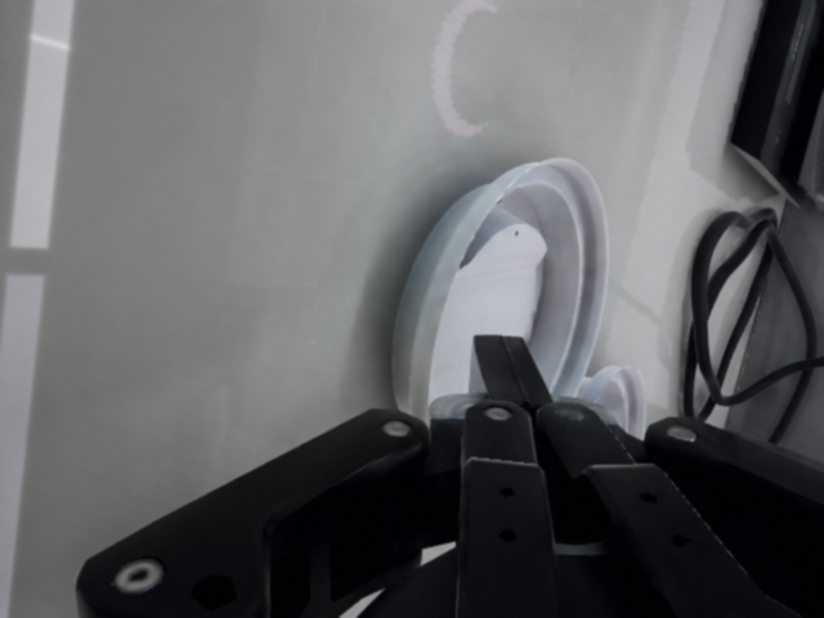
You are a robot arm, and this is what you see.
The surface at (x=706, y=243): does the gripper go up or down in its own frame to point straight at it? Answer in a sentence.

For pointing at the surface at (x=706, y=243), the required vertical shift in the gripper frame is down.

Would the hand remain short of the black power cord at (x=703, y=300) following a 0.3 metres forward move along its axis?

No

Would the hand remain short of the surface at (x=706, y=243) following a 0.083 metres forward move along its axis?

Yes

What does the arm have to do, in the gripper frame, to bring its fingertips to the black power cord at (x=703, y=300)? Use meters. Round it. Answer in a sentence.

The hand-frame displacement from the fingertips to the black power cord at (x=703, y=300) is 0.13 metres to the right, 0.05 metres down and 0.18 metres forward.

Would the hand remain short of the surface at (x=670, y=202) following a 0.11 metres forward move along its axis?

Yes

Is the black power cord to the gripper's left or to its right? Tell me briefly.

Right, judging by the image.

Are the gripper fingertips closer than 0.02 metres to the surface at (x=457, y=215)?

No

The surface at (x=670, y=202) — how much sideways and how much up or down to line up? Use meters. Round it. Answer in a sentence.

That's 0.10 metres to the right and 0.01 metres up.

